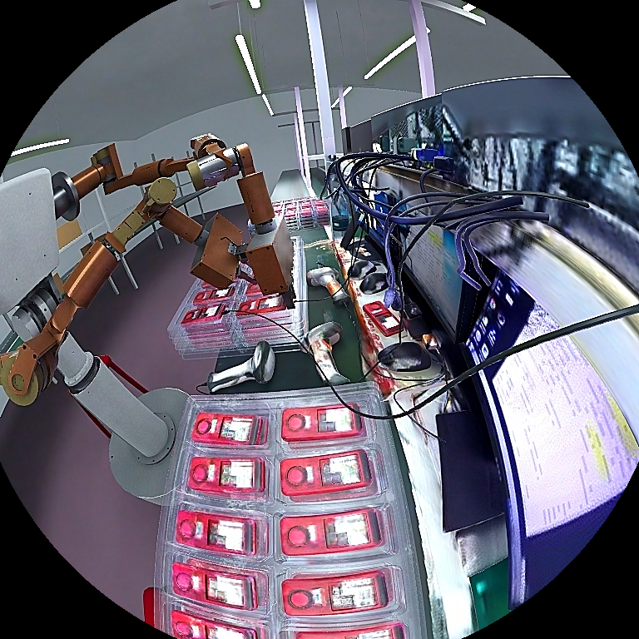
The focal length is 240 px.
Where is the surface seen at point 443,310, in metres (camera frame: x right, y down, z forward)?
(0.232, -0.016, 0.409)

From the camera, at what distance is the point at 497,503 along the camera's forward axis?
20.1cm

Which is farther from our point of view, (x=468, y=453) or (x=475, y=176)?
(x=468, y=453)

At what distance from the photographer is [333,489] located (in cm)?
23.6

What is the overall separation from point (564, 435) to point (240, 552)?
35.9cm

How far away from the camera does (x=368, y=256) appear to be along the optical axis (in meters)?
0.762

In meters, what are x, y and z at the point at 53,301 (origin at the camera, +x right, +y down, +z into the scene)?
(-0.711, -0.048, 0.358)

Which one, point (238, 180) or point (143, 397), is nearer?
point (238, 180)

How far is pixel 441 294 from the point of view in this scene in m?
0.402

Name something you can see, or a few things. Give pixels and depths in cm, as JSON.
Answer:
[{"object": "black mouse", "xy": [377, 279], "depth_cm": 60.8}]

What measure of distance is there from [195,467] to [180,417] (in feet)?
2.399

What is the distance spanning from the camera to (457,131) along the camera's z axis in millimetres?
155

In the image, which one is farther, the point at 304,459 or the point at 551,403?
the point at 304,459

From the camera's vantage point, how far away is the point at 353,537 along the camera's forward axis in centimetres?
18.9

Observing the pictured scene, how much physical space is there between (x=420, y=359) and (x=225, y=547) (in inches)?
16.47

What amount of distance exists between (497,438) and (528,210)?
0.276 metres

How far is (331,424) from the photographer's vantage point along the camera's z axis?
30.9cm

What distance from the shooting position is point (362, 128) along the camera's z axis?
49.4cm
